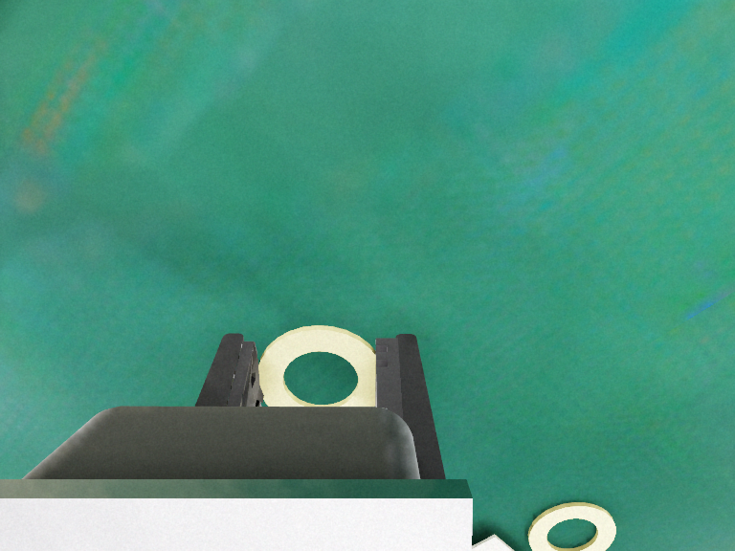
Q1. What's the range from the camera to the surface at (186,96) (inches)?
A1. 4.9 inches

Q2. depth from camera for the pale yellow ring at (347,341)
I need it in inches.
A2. 4.7 inches

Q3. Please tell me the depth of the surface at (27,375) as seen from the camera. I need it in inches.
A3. 6.2 inches

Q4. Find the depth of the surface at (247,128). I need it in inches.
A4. 5.1 inches

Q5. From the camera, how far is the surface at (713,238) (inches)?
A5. 5.6 inches

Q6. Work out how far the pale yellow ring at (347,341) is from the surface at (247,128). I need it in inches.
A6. 1.8 inches

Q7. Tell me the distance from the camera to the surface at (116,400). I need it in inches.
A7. 6.4 inches

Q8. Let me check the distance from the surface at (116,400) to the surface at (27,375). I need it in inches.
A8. 0.8 inches

